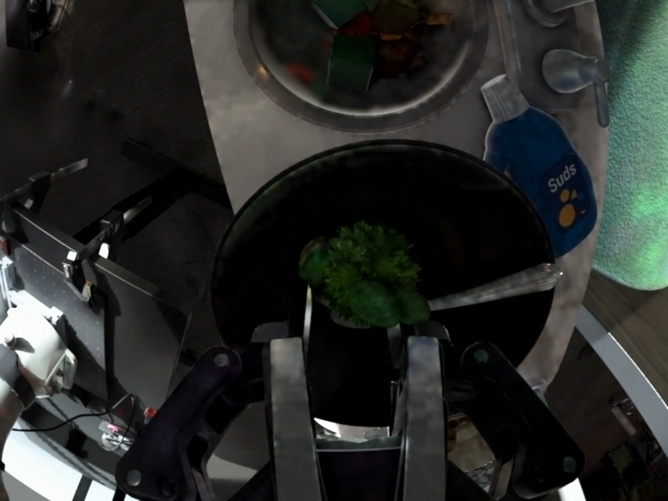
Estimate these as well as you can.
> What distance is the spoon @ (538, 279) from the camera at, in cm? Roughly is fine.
It's roughly 12 cm from the lens.
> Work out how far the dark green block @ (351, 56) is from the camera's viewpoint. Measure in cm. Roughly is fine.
Its depth is about 18 cm.
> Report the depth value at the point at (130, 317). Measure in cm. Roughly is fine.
41 cm.
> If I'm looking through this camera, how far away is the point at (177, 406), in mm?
Maybe 74 mm.
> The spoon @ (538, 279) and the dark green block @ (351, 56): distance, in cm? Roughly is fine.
They're about 18 cm apart.
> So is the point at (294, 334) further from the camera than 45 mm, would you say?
yep
